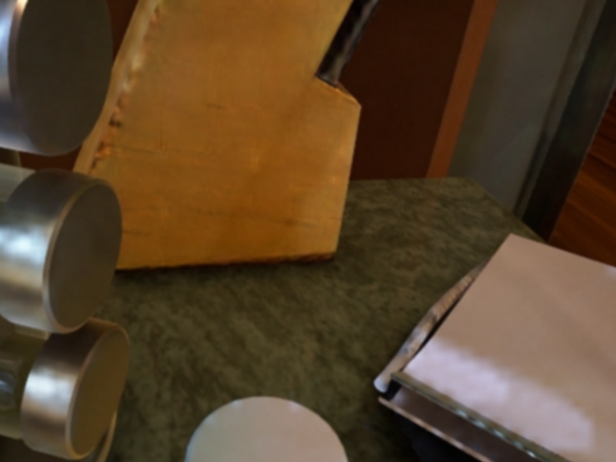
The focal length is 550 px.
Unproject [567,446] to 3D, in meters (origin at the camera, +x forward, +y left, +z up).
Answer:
(0.227, -0.103, -0.086)

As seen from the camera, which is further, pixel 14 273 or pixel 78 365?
pixel 78 365

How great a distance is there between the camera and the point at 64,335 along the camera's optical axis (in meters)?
0.176

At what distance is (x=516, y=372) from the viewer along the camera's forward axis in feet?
0.877

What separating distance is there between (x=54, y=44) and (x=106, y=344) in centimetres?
10.3

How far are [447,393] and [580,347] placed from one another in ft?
0.280

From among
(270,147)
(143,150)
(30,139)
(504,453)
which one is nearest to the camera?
(30,139)

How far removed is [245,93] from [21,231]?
18.1 centimetres

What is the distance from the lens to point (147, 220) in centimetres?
32.2

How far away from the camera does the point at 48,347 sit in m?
0.172

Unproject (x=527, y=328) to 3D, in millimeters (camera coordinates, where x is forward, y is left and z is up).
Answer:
(295, -114, -51)

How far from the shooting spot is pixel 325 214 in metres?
0.358

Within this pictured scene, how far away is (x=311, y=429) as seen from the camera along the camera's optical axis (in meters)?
0.157

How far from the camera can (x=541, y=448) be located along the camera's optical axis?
221mm

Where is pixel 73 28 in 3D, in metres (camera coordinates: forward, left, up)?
(0.126, 0.055, 0.047)

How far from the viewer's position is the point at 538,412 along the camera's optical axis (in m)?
0.244

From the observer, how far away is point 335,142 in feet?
1.083

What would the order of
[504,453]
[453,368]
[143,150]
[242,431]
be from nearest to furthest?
[242,431], [504,453], [453,368], [143,150]

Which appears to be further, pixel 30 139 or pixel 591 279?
pixel 591 279

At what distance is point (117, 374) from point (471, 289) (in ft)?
0.670

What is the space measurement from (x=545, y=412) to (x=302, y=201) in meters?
0.176

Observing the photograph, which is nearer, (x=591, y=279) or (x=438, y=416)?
(x=438, y=416)

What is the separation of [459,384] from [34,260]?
7.52 inches
